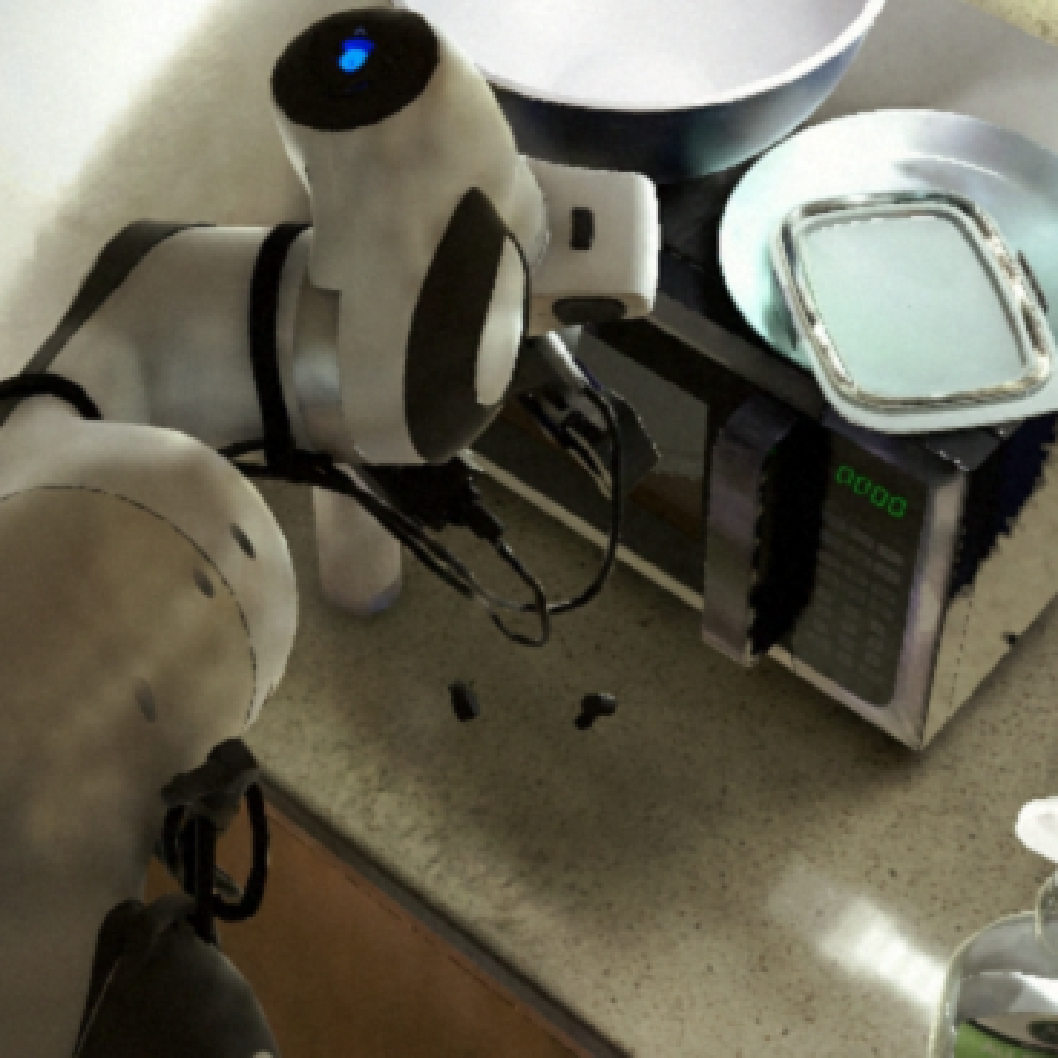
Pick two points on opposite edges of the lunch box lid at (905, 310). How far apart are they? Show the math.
Physical span ≈ 14.6 cm
Opposite edges: (785, 331), (1040, 288)
Span in pixels = √((1040 − 785)² + (331 − 288)²) = 259 px
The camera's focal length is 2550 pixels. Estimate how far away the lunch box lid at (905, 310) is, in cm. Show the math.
Depth = focal length × physical span ÷ span in pixels = 2550 × 14.6 ÷ 259 = 143.7 cm
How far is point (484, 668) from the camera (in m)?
1.60
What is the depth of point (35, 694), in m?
0.72
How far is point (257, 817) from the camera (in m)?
0.76
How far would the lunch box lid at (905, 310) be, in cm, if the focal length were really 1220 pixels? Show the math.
Depth = focal length × physical span ÷ span in pixels = 1220 × 14.6 ÷ 259 = 68.8 cm
